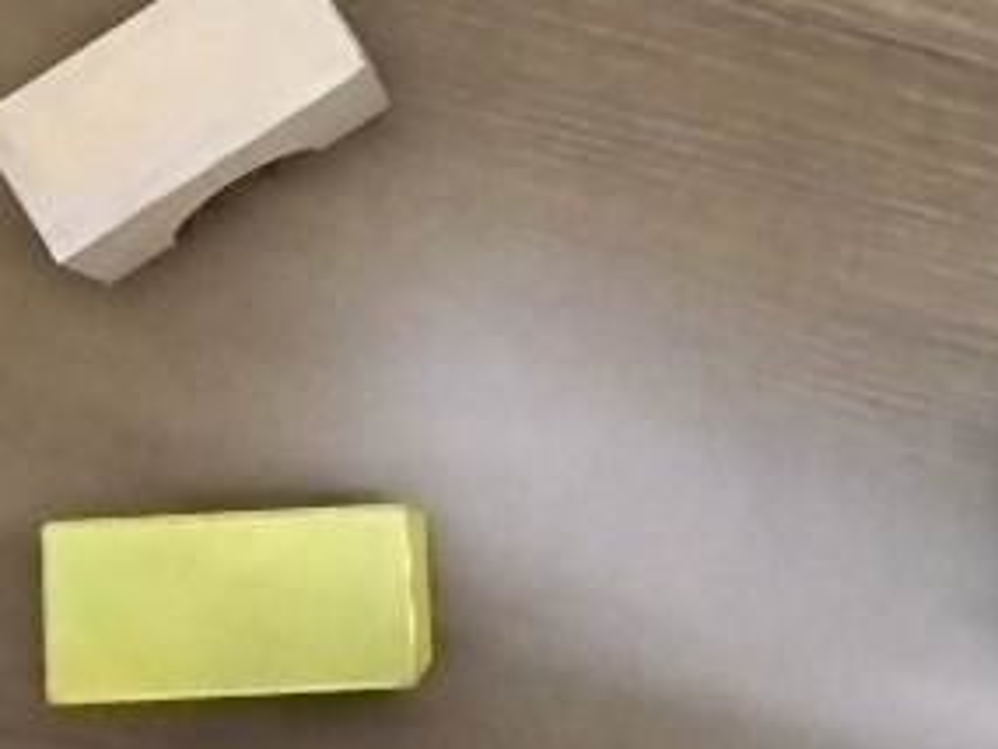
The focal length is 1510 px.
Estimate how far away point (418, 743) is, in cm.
27.1
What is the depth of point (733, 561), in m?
0.272
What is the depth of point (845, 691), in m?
0.270
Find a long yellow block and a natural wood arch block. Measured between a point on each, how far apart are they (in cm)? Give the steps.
Long yellow block: pixel (246, 638), depth ≈ 24.5 cm
Natural wood arch block: pixel (288, 78), depth ≈ 25.1 cm
Offset across the image ≈ 9.2 cm
Depth offset = 25.1 - 24.5 = 0.6 cm
Total distance = √(offset across the image² + depth offset²) = √(9.2² + 0.6²) = 9.2 cm
